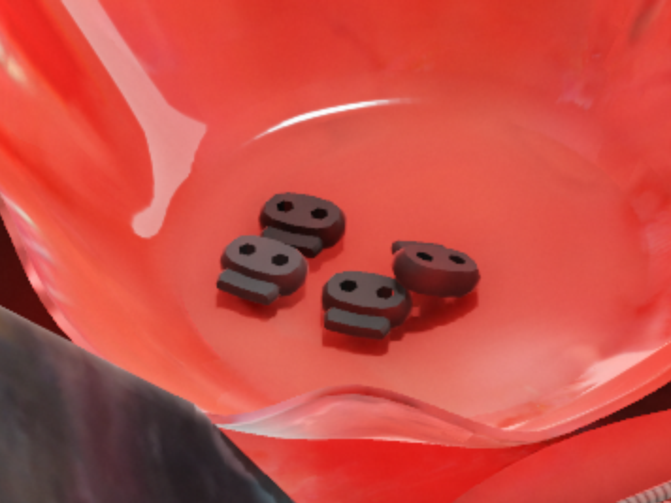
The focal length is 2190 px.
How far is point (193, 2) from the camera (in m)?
0.567
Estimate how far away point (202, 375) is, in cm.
49.5
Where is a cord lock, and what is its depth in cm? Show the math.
Location: (426, 277)
Edges: (390, 264), (480, 275)
Apparent span = √((480 - 390)² + (275 - 264)²) = 91 px
Physical span ≈ 2.2 cm
Distance from the camera = focal length × physical span / apparent span = 2190 × 2.2 / 91 = 52.9 cm
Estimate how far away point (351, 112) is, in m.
0.579
